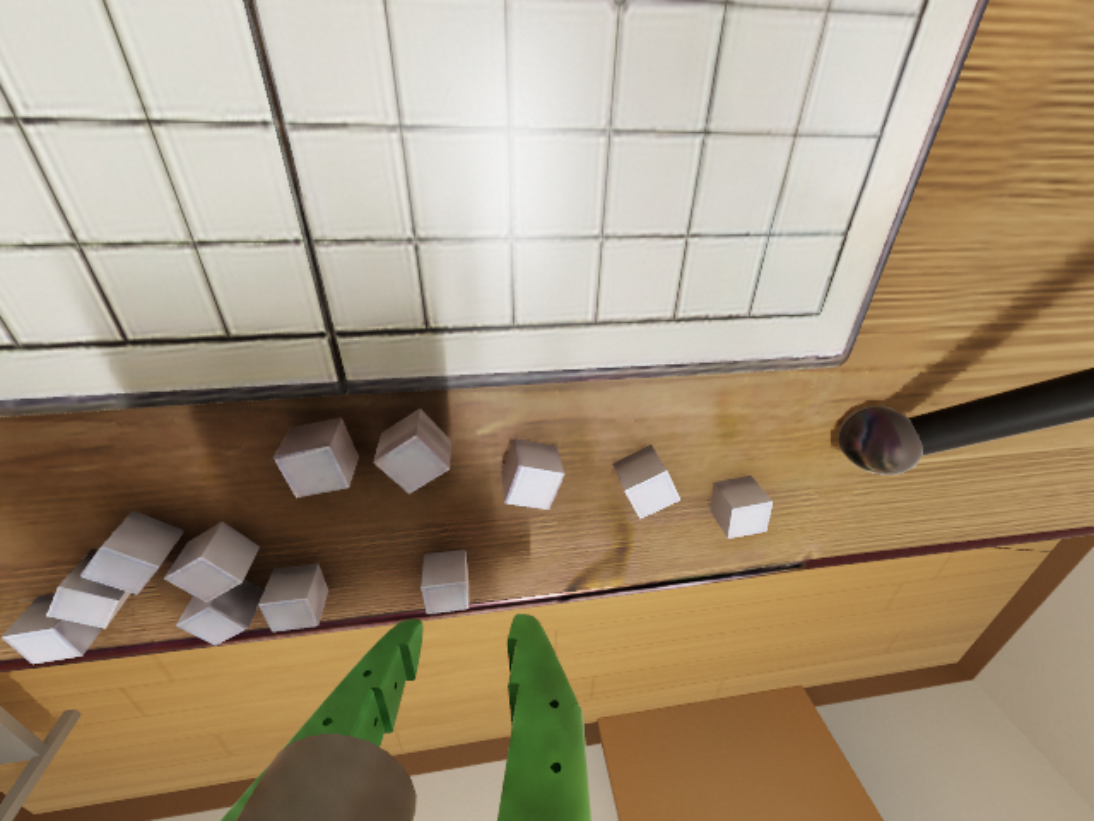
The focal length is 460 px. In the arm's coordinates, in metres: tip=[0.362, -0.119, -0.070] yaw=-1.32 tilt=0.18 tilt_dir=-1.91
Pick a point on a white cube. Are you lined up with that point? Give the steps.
White cube: at (436, 577)
Going straight down, the gripper lands at: (478, 551)
Offset right in the image ≈ -0.011 m
Offset up in the image ≈ 0.003 m
Image right, in the arm's axes = (cos(yaw), sin(yaw)) = (cos(-1.32), sin(-1.32)) = (0.248, -0.969)
Image up, in the arm's axes = (-sin(yaw), cos(yaw)) = (0.969, 0.248)
Move = offset right × image right + offset up × image up = -0.011 × (0.248, -0.969) + 0.003 × (0.969, 0.248) = (0.000, 0.011) m
Goal = tip + move = (0.362, -0.119) + (0.000, 0.011) = (0.362, -0.108) m
Length of the move = √(0.000² + 0.011²) = 0.011 m
Lined up (within 0.02 m)? 0.011 < 0.02, so yes
